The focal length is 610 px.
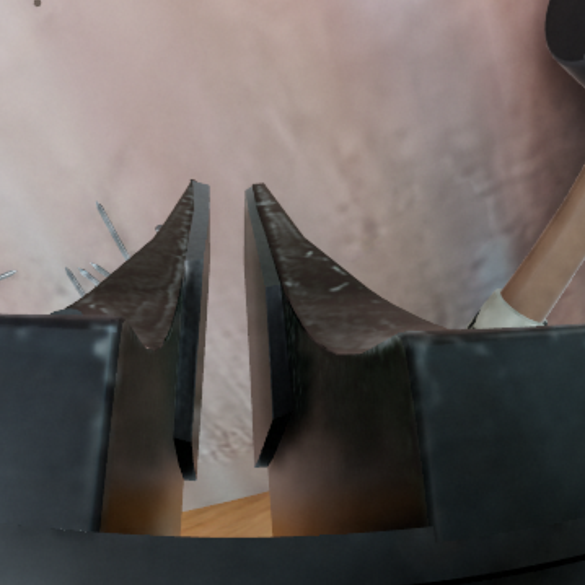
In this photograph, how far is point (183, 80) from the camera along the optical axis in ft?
0.598

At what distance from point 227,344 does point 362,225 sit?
0.076m

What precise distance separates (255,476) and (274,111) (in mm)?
199

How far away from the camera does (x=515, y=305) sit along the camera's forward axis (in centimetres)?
20.4

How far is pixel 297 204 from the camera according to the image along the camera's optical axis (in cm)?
21.5

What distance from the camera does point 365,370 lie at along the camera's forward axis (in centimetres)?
4.4

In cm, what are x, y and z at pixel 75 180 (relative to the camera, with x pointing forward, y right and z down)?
(19.9, -7.5, -3.8)

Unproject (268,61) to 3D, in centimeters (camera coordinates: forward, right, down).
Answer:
(18.2, -0.6, -7.2)

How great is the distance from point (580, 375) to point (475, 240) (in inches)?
8.20

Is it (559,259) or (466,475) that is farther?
(559,259)

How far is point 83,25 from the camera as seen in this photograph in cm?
16.6

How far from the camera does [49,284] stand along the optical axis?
0.226 m

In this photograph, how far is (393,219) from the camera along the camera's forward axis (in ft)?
0.734

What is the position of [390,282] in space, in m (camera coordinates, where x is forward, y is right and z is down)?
(0.242, 0.039, -0.003)

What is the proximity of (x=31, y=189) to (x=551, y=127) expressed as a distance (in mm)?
190

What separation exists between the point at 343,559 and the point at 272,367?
5.7cm

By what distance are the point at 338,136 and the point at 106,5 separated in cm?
8.7

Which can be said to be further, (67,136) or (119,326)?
(67,136)

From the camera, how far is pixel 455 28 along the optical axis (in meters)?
0.181

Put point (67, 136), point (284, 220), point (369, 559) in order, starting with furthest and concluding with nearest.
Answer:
1. point (67, 136)
2. point (284, 220)
3. point (369, 559)

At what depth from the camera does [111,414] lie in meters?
0.031

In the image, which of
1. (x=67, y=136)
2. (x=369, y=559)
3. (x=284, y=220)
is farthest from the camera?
(x=67, y=136)
